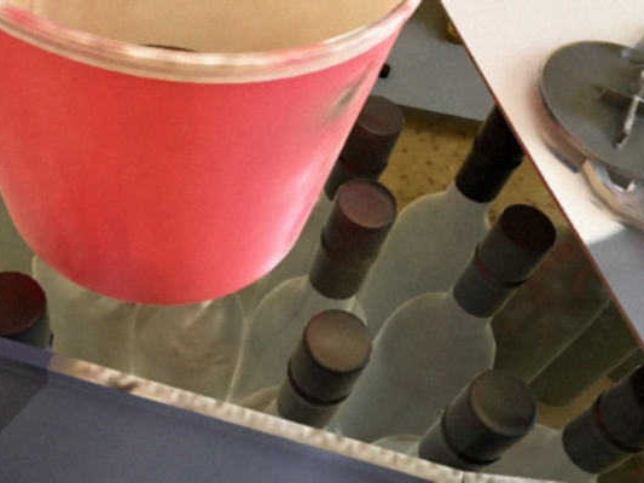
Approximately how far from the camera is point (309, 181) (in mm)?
268

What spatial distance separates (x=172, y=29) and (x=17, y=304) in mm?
147

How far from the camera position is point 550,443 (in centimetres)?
42.3

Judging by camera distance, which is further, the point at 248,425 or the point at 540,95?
the point at 540,95

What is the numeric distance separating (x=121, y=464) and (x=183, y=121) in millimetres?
124

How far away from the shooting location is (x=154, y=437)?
253 mm

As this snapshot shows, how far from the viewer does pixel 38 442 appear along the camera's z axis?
25.5 cm

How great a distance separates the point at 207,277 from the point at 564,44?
0.751 ft

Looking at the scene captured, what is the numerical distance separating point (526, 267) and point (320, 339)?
0.130m

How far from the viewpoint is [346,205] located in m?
0.369

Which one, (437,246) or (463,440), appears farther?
(437,246)

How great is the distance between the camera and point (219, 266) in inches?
11.30

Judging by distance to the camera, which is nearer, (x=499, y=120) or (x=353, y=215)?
(x=353, y=215)

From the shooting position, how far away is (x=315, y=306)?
16.94 inches

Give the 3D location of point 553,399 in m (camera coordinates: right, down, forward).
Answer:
(0.213, 0.145, 0.717)

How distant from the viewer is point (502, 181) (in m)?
0.477

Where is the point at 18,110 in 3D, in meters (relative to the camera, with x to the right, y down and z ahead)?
(-0.083, -0.036, 0.210)
